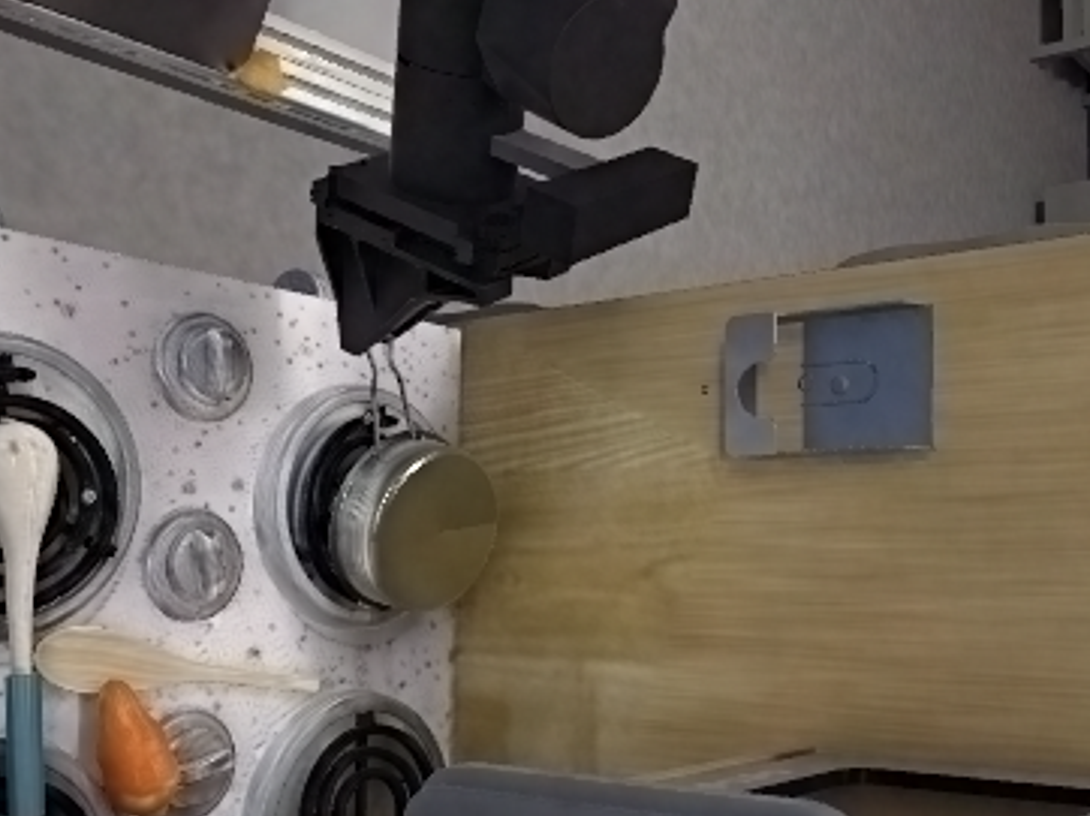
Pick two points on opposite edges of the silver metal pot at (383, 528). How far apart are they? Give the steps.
Actual span ≈ 8.1 cm
Opposite edges: (352, 464), (496, 497)
Apparent span = √((496 - 352)² + (497 - 464)²) = 148 px
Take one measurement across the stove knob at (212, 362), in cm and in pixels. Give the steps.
Actual span ≈ 3.5 cm
Opposite edges: (212, 328), (212, 402)
Apparent span = 402 - 328 = 74 px
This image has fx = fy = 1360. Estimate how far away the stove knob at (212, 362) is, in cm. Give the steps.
Distance = focal length × actual span / apparent span = 1360 × 3.5 / 74 = 64.3 cm
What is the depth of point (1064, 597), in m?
0.588
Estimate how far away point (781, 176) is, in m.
2.340
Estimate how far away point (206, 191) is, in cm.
138.0
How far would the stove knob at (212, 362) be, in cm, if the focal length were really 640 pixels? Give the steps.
Distance = focal length × actual span / apparent span = 640 × 3.5 / 74 = 30.3 cm
